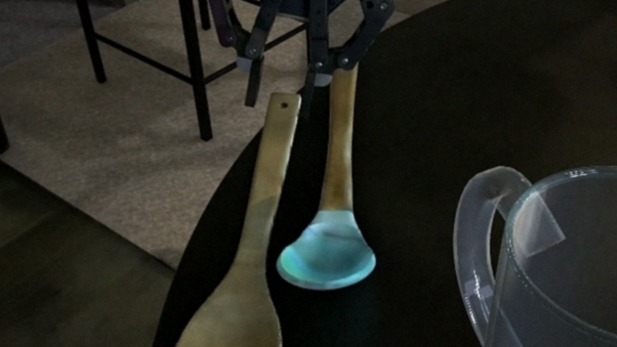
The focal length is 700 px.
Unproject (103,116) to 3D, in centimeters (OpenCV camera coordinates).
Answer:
(-56.8, -15.7, 194.1)

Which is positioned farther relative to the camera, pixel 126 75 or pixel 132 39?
pixel 132 39

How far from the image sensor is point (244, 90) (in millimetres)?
1997

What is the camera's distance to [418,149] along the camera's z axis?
0.528 m

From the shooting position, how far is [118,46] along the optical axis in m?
1.899

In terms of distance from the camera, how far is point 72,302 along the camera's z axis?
4.705 feet

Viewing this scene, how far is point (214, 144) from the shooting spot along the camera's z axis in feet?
5.931

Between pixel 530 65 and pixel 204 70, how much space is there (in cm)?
159.0

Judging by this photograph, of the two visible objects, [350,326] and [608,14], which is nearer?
[350,326]

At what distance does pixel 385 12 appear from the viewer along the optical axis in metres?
0.487

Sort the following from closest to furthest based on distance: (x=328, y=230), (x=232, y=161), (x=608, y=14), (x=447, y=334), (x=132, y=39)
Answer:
1. (x=447, y=334)
2. (x=328, y=230)
3. (x=608, y=14)
4. (x=232, y=161)
5. (x=132, y=39)

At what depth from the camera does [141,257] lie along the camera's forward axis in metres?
1.523

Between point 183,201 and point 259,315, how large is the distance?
1.264m

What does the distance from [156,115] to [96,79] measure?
0.936 ft

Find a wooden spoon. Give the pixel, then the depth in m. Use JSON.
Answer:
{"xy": [231, 308], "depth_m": 0.413}

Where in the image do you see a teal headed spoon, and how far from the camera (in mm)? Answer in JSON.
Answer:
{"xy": [342, 250], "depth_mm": 446}

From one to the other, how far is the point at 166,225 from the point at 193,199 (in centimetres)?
9.8

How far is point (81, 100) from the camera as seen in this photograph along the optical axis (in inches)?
79.21

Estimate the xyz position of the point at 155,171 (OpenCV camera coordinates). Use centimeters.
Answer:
(-38.0, -0.5, 173.7)

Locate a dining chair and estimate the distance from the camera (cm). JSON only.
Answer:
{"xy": [204, 113], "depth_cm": 176.9}
